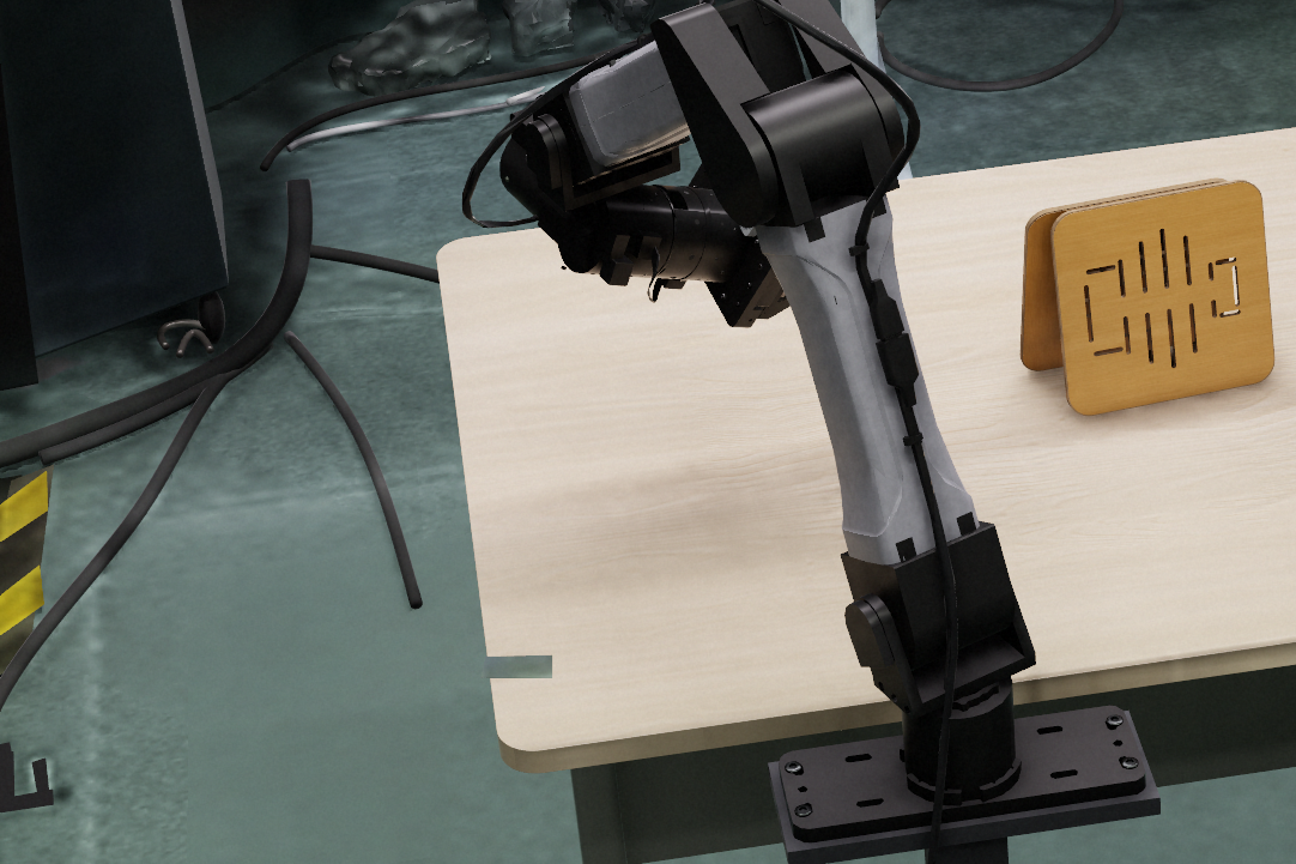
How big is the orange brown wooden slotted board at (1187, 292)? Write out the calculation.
Physical span ≈ 14.1 cm
Edges: (1058, 317), (1268, 278)
Apparent span = √((1268 - 1058)² + (317 - 278)²) = 214 px
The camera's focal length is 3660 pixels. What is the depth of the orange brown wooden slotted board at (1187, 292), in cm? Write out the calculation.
Distance from the camera = focal length · physical span / apparent span = 3660 · 14.1 / 214 = 241.1 cm
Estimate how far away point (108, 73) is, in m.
3.618
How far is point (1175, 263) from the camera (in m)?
2.348
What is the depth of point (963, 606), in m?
1.990
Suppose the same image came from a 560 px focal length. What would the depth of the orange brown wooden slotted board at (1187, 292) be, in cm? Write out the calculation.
Distance from the camera = focal length · physical span / apparent span = 560 · 14.1 / 214 = 36.9 cm
